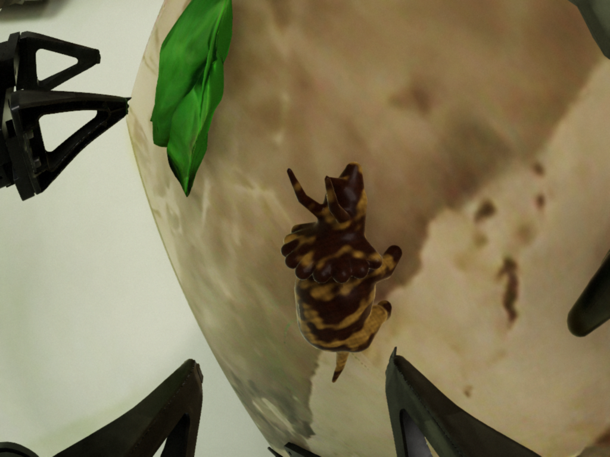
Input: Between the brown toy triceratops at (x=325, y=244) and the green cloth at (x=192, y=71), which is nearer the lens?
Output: The brown toy triceratops.
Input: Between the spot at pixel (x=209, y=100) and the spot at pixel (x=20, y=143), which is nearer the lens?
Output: The spot at pixel (x=20, y=143).
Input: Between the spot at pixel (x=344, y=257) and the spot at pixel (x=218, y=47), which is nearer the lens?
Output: The spot at pixel (x=344, y=257).
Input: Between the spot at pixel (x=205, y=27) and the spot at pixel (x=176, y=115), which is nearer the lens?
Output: The spot at pixel (x=205, y=27).
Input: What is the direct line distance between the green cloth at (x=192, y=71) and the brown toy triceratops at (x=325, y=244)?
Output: 15.1 cm.
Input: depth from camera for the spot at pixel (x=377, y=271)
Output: 12.1 cm.
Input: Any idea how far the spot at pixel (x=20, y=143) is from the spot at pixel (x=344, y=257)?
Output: 16.9 cm.
